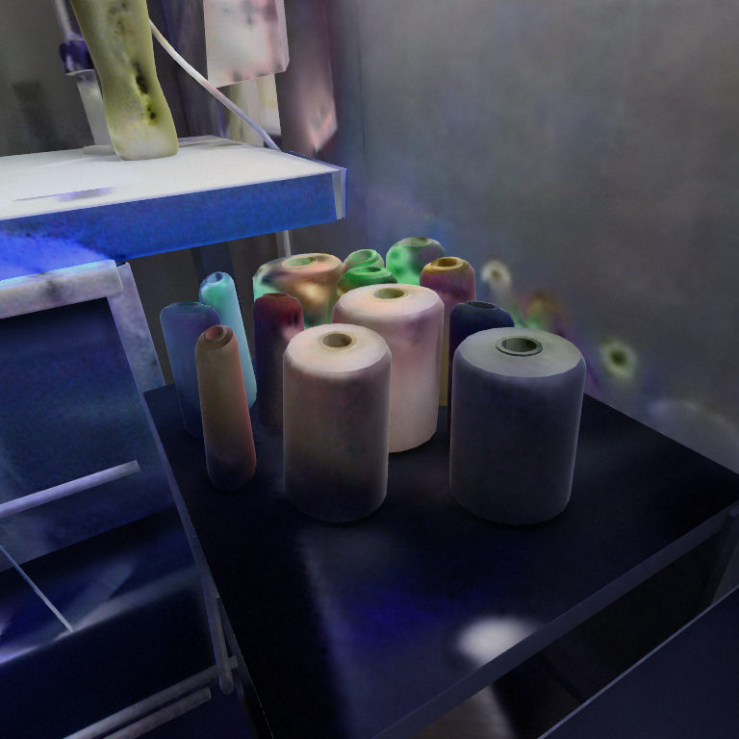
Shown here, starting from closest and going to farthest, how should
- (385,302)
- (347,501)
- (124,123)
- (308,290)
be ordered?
(347,501) → (385,302) → (308,290) → (124,123)

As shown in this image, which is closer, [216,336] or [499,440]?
[499,440]

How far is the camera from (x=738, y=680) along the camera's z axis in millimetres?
209

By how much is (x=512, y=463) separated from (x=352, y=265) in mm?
190

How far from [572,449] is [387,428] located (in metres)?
0.093

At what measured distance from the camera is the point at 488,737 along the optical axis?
15.15 inches

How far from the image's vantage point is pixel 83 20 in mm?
530

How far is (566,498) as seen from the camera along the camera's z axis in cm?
26.8

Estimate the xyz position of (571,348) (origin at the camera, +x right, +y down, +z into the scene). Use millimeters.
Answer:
(96, -10, 239)

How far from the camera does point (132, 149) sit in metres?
0.587

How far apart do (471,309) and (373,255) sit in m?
0.119

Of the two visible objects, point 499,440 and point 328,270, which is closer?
point 499,440

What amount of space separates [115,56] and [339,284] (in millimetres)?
430

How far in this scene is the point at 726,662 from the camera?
0.215 m

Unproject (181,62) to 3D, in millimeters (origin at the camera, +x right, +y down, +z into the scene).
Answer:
(-217, -354, 576)

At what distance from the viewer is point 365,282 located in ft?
1.109

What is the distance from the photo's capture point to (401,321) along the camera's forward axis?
28.5 centimetres
